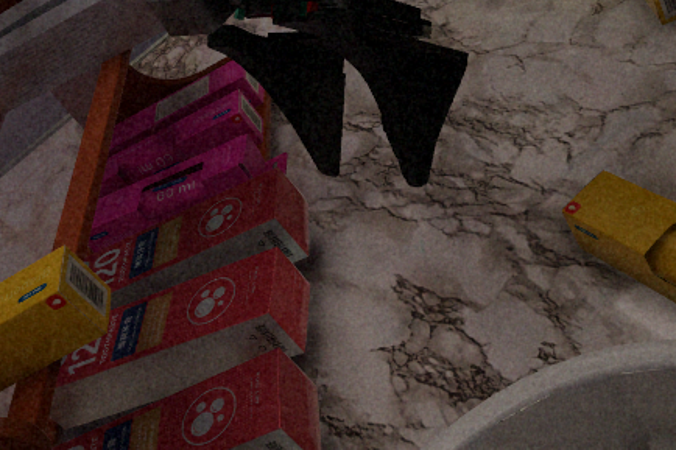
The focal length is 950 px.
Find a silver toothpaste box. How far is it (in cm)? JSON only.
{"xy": [67, 38], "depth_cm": 69.9}
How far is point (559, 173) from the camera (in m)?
0.612
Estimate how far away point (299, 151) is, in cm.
78.8
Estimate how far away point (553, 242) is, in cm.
57.4
